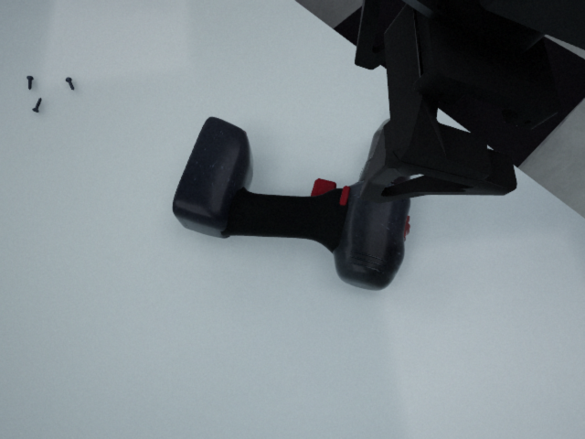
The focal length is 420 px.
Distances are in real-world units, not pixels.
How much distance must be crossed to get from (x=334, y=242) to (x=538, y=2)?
0.250 m

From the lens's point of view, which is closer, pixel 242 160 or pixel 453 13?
pixel 453 13

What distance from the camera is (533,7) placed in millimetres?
144

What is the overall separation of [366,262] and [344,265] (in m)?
0.019

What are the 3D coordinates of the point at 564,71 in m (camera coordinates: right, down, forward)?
(0.677, -0.368, 1.051)

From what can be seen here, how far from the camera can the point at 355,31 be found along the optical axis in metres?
1.152

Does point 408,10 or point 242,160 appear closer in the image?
point 408,10

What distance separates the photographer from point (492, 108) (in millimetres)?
1024

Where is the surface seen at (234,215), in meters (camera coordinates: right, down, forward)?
(-0.052, -0.004, 0.378)

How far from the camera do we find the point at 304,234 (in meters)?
0.379

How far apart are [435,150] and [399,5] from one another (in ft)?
3.884

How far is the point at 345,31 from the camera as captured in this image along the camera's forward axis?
3.786 feet

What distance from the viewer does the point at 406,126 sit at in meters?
0.168

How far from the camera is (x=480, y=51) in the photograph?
170 mm

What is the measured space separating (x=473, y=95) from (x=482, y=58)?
17mm

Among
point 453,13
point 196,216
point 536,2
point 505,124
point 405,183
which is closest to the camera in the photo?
point 536,2

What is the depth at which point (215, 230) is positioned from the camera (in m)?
0.381
